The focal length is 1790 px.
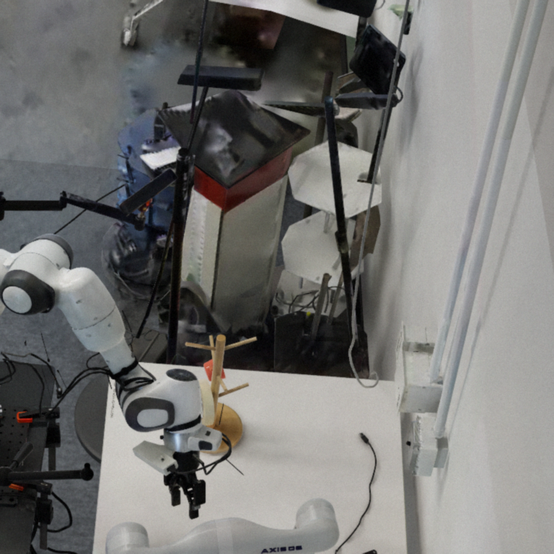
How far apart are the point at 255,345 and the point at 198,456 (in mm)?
1635

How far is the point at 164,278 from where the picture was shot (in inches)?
229.02

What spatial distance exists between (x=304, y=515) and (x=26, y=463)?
79.7 cm

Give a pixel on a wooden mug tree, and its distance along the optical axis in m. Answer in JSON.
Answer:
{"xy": [231, 428], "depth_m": 4.561}

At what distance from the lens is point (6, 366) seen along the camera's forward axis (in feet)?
15.034

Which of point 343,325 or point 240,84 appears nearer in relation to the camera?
point 240,84

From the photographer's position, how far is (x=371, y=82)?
5.018 m

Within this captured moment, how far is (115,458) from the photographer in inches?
176.13

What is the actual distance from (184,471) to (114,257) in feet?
6.193

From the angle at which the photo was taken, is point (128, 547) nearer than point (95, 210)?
Yes

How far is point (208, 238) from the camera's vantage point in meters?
5.201

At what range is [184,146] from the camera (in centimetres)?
503.3

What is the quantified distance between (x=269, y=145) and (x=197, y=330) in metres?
0.654

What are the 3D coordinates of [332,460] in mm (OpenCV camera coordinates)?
(142, 465, 4541)

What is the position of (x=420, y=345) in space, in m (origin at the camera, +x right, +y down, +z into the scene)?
(0.349, 0.168, 4.364)

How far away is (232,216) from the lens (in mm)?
5144

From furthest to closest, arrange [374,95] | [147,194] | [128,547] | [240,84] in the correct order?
[374,95] → [240,84] → [147,194] → [128,547]

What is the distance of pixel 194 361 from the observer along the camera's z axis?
5.585 meters
